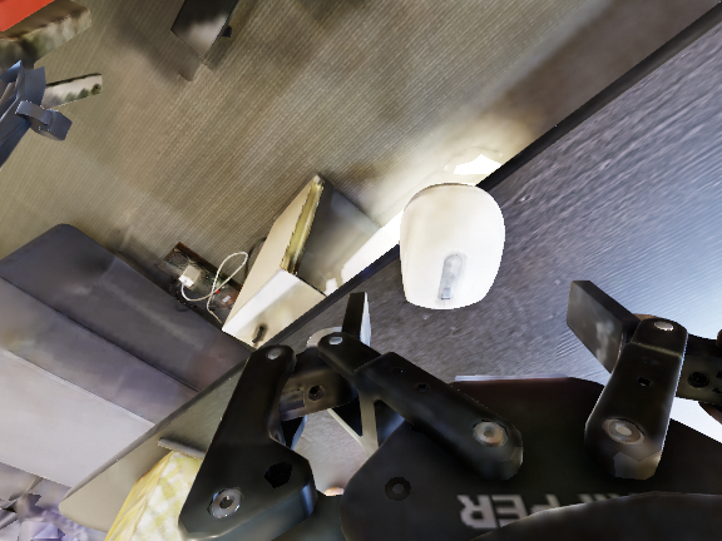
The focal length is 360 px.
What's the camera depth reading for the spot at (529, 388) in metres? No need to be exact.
Approximately 0.09m.
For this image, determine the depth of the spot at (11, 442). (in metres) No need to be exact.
Approximately 1.04m.
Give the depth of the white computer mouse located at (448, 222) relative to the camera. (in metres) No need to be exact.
Approximately 0.19m.
